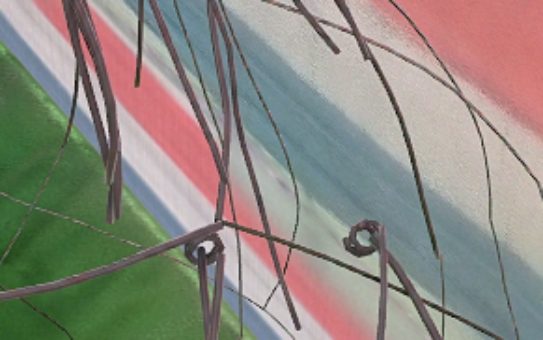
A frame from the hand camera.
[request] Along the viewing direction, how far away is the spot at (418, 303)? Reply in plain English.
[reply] Its depth is about 8.3 in.
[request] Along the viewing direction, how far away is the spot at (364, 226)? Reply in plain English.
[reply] Its depth is about 8.5 in.
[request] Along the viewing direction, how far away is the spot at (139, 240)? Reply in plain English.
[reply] Its depth is about 21.4 in.
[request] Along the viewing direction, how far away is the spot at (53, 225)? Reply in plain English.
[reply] Its depth is about 21.5 in.
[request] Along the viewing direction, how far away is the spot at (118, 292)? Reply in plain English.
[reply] Its depth is about 20.7 in.
